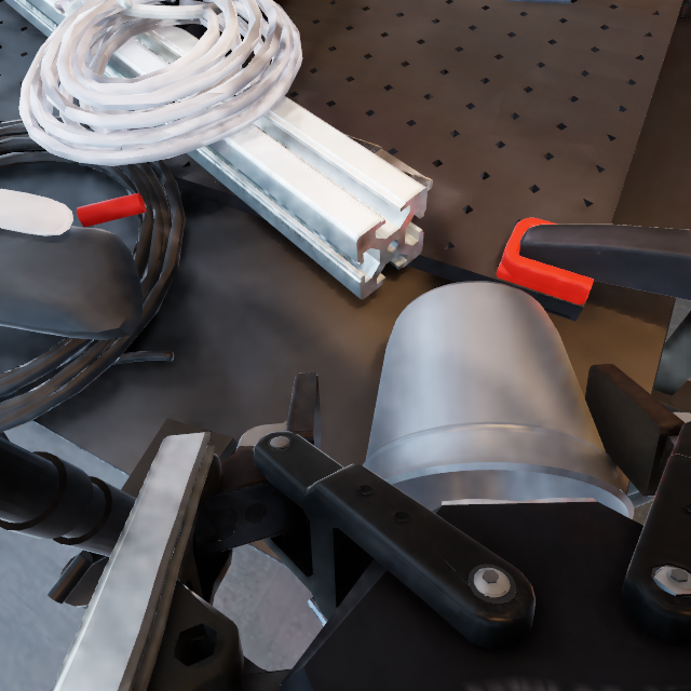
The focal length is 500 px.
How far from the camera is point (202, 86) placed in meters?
0.205

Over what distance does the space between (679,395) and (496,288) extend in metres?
0.150

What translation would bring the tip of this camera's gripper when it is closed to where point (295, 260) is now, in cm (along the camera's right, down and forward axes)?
(-5.9, -5.3, 8.1)

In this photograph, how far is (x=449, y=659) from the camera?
0.220ft

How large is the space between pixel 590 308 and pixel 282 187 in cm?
14.5

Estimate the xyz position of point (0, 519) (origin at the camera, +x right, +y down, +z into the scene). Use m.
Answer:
(-0.089, 0.045, 0.130)

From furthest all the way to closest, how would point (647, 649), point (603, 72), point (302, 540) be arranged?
point (603, 72) > point (302, 540) > point (647, 649)

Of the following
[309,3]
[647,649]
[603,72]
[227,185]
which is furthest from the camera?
[309,3]

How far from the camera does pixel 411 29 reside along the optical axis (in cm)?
32.8

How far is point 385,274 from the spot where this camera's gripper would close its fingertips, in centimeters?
8.6

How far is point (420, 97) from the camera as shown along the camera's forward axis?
11.50 inches

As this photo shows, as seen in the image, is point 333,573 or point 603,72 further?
point 603,72

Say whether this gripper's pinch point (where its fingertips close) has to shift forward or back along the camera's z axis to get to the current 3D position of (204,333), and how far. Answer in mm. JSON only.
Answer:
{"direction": "forward", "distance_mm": 64}

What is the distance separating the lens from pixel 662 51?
0.297 m

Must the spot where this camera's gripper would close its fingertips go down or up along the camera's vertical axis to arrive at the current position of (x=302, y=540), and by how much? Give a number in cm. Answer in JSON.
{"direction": "down", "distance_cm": 3.4}

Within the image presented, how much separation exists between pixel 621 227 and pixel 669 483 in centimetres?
13.7

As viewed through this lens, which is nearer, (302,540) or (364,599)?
(364,599)

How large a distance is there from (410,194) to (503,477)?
0.371 ft

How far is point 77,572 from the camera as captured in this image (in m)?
0.166

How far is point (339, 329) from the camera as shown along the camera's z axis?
22.9 centimetres

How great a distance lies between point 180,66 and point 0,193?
0.324ft

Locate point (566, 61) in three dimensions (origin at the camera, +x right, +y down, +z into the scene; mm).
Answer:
(131, -169, 299)

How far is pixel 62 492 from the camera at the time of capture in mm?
132

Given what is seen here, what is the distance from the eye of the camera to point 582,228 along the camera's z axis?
0.669ft

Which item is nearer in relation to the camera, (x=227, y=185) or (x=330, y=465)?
(x=330, y=465)

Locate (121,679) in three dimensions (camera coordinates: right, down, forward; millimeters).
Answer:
(-27, 40, 60)

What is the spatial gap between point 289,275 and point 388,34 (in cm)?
19.5
